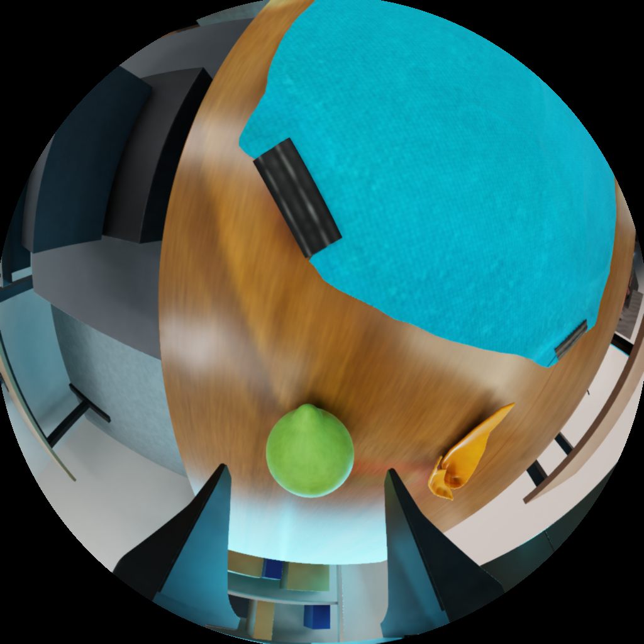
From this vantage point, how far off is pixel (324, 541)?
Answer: The camera is 243 mm from pixel (324, 541).
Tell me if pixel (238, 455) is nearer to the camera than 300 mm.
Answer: Yes.
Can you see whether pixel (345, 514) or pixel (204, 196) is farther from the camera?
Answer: Looks like pixel (345, 514).
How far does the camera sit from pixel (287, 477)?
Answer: Around 86 mm.
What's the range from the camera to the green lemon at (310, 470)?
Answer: About 83 mm from the camera.
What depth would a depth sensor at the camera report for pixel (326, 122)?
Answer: It's roughly 71 mm from the lens.
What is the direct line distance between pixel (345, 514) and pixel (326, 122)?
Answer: Around 327 mm.
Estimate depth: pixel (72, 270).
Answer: About 175 mm.
